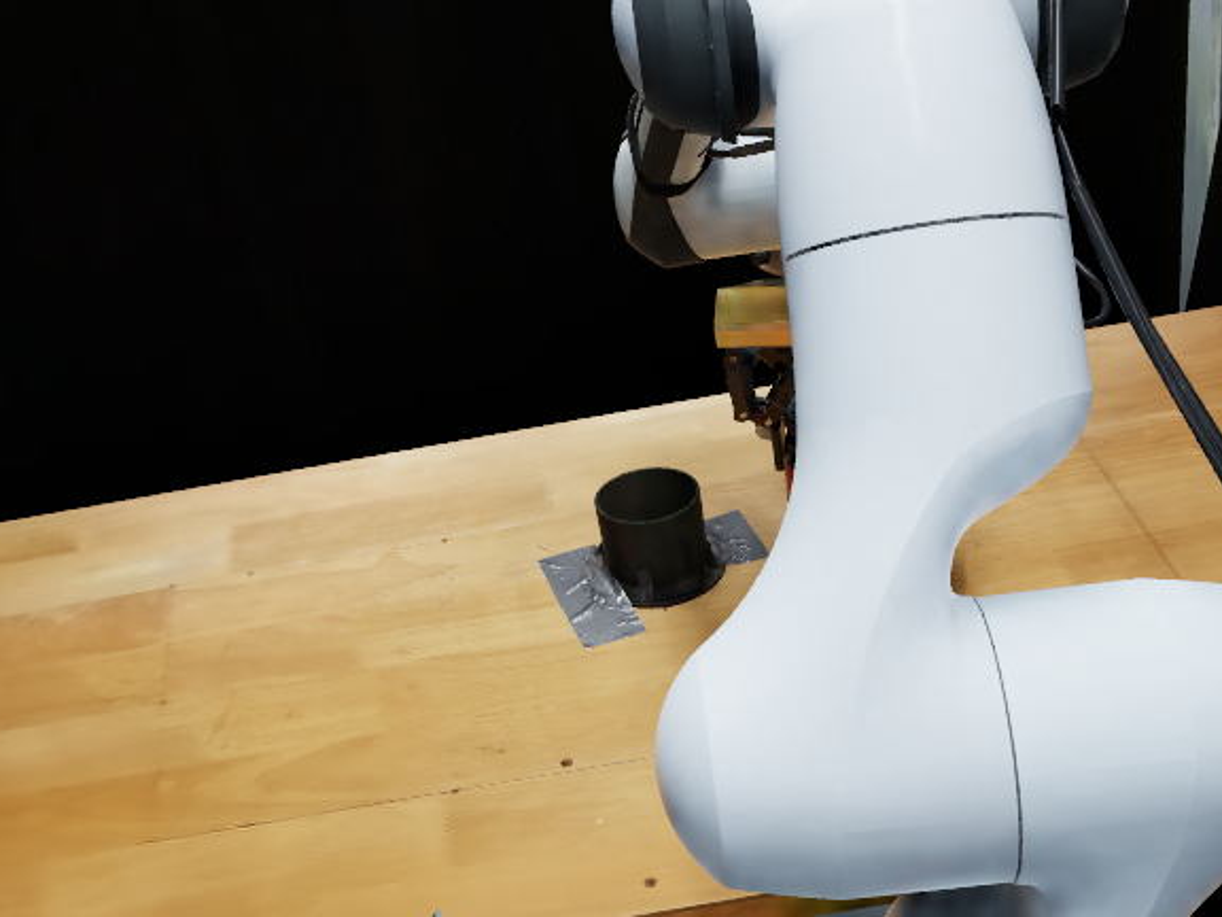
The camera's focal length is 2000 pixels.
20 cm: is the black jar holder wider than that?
No

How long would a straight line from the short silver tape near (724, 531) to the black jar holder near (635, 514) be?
7 cm

